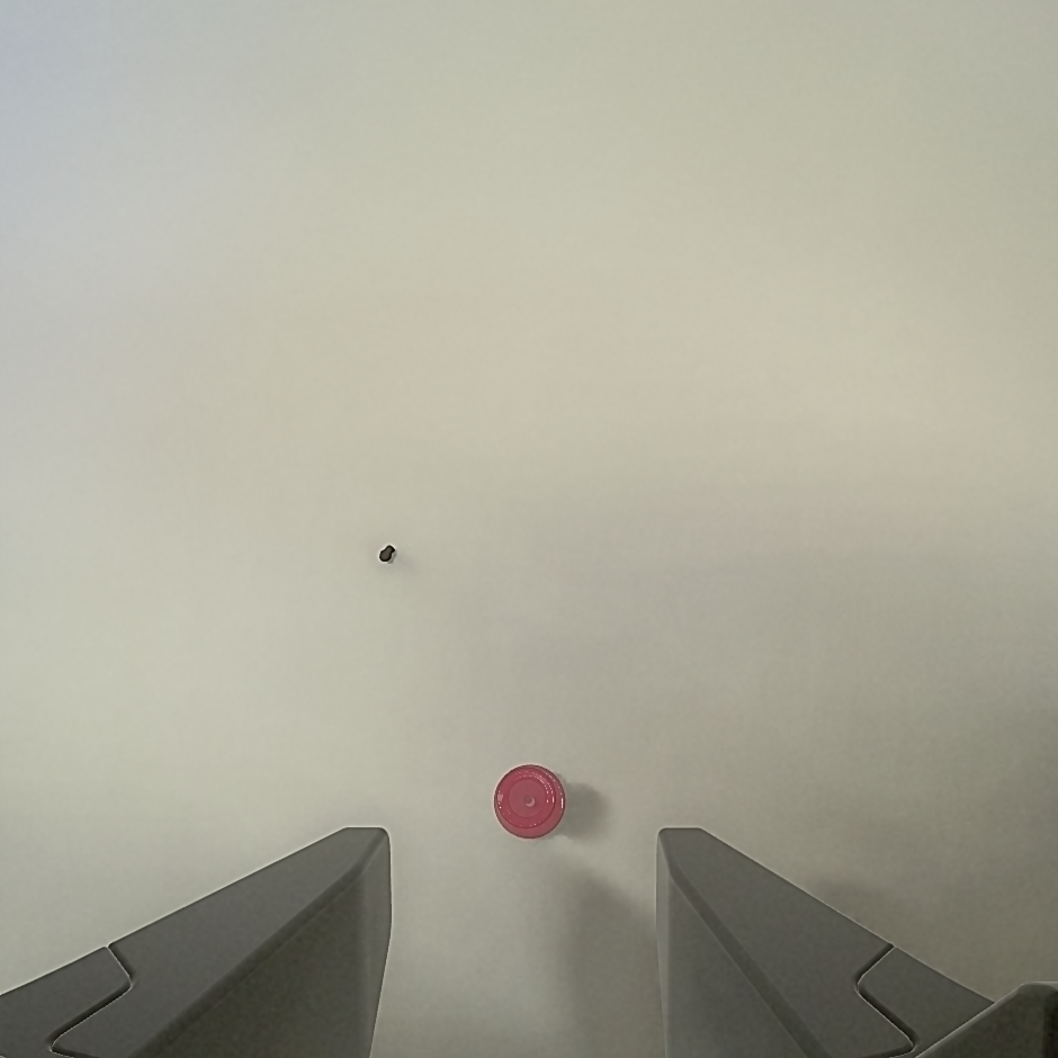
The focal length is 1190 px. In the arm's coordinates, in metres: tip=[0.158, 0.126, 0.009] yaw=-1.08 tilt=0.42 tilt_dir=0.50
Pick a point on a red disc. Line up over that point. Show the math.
Red disc: at (539, 798)
Where the gripper would land: (537, 874)
Gap right in the image ≈ 0.000 m
Gap up in the image ≈ 0.009 m
Image right, in the arm's axes = (cos(yaw), sin(yaw)) = (cos(-1.08), sin(-1.08)) = (0.471, -0.882)
Image up, in the arm's axes = (-sin(yaw), cos(yaw)) = (0.882, 0.471)
Move = gap right × image right + gap up × image up = 0.000 × (0.471, -0.882) + 0.009 × (0.882, 0.471) = (0.008, 0.004) m
Target = tip + move = (0.158, 0.126) + (0.008, 0.004) = (0.166, 0.130) m
Length of the move = √(0.008² + 0.004²) = 0.009 m
Lined up before moving (within 0.02 m)? 0.009 < 0.02, so yes
